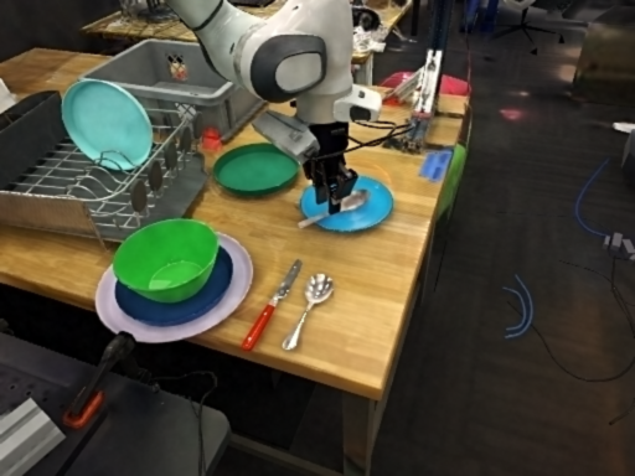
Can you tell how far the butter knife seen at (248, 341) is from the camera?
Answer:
around 653 millimetres
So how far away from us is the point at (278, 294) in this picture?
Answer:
around 728 millimetres
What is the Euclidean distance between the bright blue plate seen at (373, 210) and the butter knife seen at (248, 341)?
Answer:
around 359 millimetres
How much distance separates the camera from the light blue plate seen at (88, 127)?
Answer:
around 936 millimetres
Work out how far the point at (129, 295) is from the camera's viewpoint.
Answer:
around 739 millimetres
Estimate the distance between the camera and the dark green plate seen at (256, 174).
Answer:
around 989 millimetres
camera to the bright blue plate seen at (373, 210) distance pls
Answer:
around 872 millimetres
